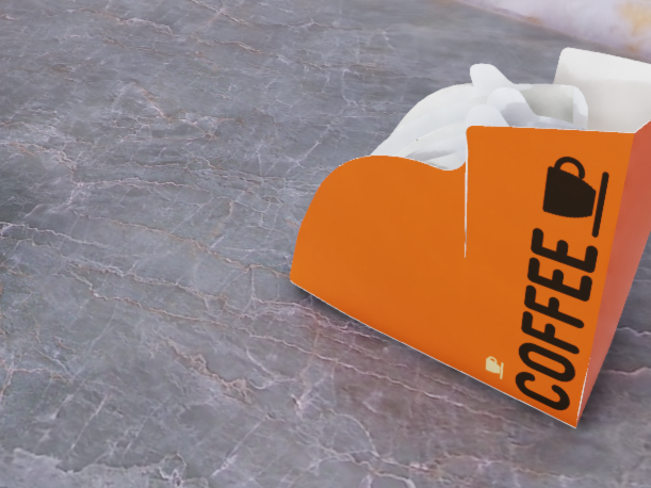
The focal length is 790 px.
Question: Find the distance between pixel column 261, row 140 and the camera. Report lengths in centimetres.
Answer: Its depth is about 45.8 cm.

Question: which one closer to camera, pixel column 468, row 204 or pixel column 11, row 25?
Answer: I'd say pixel column 468, row 204.

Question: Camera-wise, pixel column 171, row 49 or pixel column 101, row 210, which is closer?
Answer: The closer one is pixel column 101, row 210.

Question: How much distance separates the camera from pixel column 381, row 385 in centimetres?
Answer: Somewhere near 33.3 cm.

